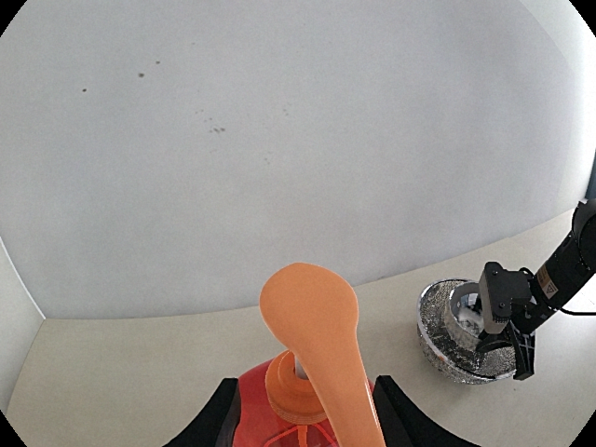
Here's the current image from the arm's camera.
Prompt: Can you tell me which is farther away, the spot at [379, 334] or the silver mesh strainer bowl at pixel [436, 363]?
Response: the spot at [379, 334]

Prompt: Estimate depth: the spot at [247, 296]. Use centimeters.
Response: approx. 42.0 centimeters

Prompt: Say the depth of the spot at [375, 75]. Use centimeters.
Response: approx. 30.2 centimeters

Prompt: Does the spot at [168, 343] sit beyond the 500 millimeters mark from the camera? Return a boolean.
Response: false

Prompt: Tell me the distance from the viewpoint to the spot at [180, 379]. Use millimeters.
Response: approx. 281 millimeters

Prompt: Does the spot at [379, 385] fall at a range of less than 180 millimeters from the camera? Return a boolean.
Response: true

